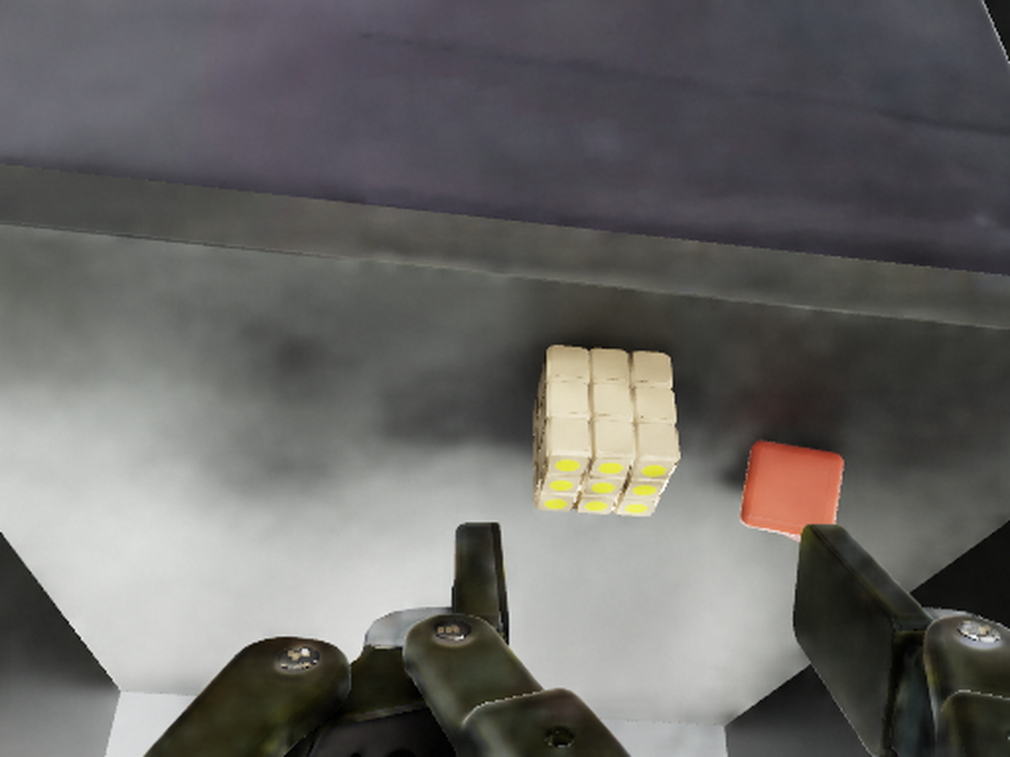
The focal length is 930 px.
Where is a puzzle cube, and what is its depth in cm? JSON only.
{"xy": [584, 434], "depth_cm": 21.4}
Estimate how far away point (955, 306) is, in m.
0.221
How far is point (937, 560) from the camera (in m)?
0.335
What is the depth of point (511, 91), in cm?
25.9
